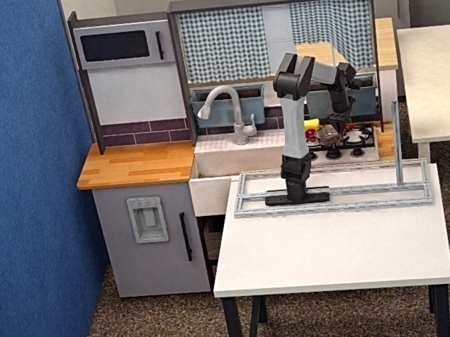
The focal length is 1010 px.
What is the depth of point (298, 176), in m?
3.09
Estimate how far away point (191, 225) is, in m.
3.50
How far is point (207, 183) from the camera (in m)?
3.39
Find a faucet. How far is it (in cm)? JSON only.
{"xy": [204, 114], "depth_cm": 341.0}
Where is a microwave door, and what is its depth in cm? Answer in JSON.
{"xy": [112, 47], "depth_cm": 337.1}
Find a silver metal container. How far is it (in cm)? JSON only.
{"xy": [327, 136], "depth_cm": 340.6}
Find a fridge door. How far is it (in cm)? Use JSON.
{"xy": [156, 246], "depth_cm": 355.7}
